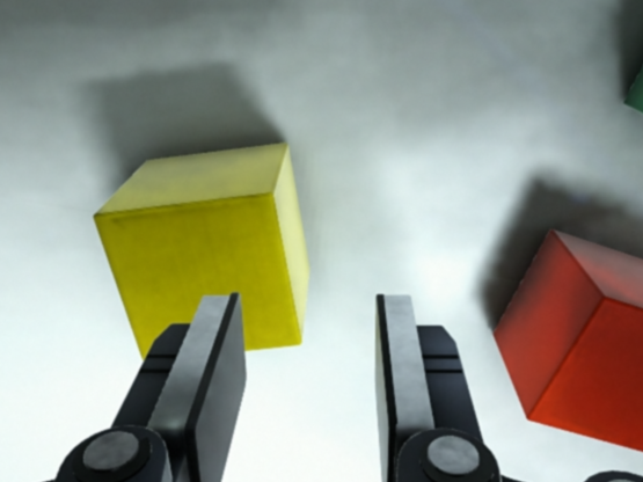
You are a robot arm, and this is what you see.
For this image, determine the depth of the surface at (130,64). about 19.1 cm
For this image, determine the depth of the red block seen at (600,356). about 17.4 cm
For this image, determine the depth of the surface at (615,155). about 19.8 cm
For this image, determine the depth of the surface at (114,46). about 18.9 cm
